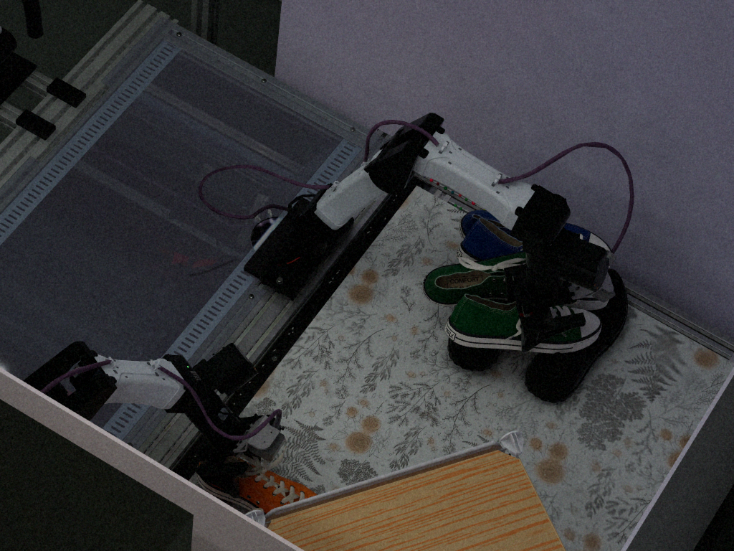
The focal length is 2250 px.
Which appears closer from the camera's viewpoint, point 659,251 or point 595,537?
point 595,537

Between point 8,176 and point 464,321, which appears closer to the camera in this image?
point 464,321

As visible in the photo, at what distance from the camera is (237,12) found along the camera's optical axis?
5157 mm

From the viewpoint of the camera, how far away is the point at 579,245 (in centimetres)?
344.9

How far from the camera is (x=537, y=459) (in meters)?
3.659

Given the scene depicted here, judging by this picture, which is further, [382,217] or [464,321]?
[382,217]

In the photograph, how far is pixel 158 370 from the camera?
10.801 feet

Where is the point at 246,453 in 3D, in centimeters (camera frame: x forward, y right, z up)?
(355.3, -19.1, -28.1)

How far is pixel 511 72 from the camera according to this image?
371.3 cm

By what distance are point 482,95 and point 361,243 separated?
1.101 feet

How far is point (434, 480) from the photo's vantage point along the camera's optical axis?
324.7cm

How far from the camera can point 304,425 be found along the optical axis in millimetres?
3655

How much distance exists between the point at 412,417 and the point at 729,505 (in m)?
0.815

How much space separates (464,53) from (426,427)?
62.5 centimetres

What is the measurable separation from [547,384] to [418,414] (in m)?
0.217

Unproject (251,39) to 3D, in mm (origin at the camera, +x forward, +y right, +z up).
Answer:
(5114, -263, 535)

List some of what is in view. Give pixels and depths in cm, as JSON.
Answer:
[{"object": "green shoe", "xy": [489, 330], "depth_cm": 360.4}]

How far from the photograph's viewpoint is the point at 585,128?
371.1 centimetres
